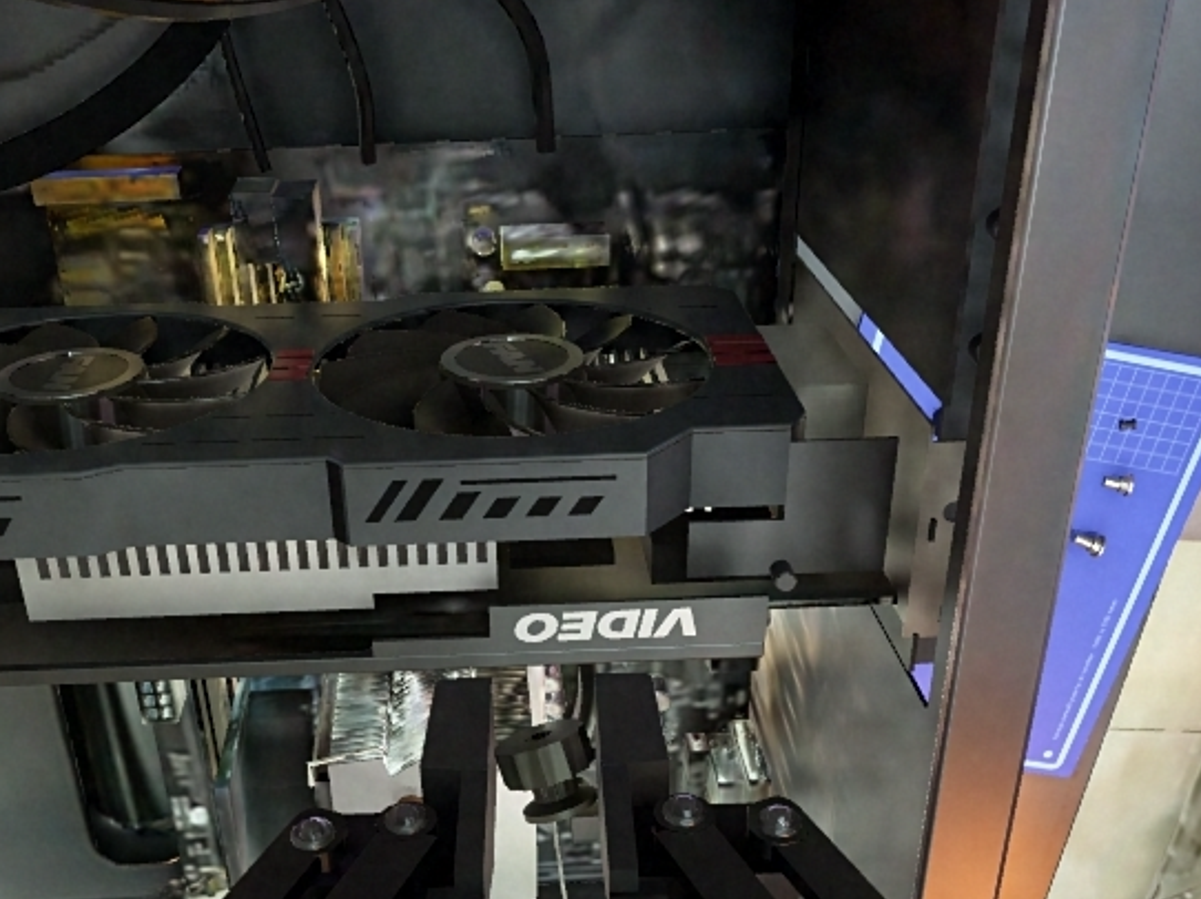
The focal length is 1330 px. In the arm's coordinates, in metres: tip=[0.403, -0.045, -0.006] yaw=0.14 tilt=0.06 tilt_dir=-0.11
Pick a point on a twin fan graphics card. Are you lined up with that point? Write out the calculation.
Twin fan graphics card: pixel (406, 435)
Going straight down, the gripper lands at: (522, 525)
Offset right in the image ~ -0.019 m
Offset up in the image ~ 0.013 m
Image right, in the arm's axes = (cos(yaw), sin(yaw)) = (cos(0.14), sin(0.14)) = (0.990, 0.140)
Image up, in the arm's axes = (-sin(yaw), cos(yaw)) = (-0.140, 0.990)
Move = offset right * image right + offset up * image up = -0.019 * (0.990, 0.140) + 0.013 * (-0.140, 0.990) = (-0.021, 0.010) m
Target = tip + move = (0.403, -0.045) + (-0.021, 0.010) = (0.382, -0.035) m
Length of the move = sqrt((-0.021)**2 + 0.010**2) = 0.023 m
Lined up (within 0.02 m)? 0.023 >= 0.02, so no
